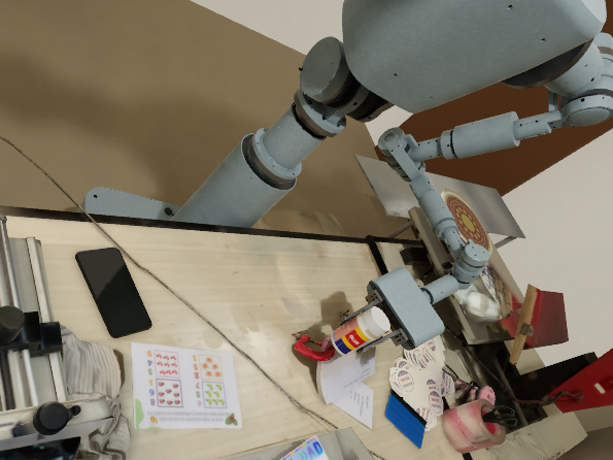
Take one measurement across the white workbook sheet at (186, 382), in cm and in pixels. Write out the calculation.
Actual span ≈ 14.9 cm
Edges: (186, 347), (186, 428)
Apparent span = 428 - 347 = 81 px
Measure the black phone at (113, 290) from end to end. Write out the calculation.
Actual span ≈ 17.0 cm
Edges: (95, 249), (133, 333)
Apparent span = √((133 - 95)² + (333 - 249)²) = 92 px
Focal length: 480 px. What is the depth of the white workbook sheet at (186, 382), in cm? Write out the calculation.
Distance = focal length · actual span / apparent span = 480 · 14.9 / 81 = 88.3 cm
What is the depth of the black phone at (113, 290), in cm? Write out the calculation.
Distance = focal length · actual span / apparent span = 480 · 17.0 / 92 = 88.7 cm
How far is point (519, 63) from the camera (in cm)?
74.9
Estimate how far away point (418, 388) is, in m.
1.252
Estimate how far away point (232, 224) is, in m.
1.166
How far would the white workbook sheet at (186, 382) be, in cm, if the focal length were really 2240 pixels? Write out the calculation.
Distance = focal length · actual span / apparent span = 2240 · 14.9 / 81 = 412.0 cm
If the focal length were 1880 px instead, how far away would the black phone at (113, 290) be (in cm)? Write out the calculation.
Distance = focal length · actual span / apparent span = 1880 · 17.0 / 92 = 347.4 cm
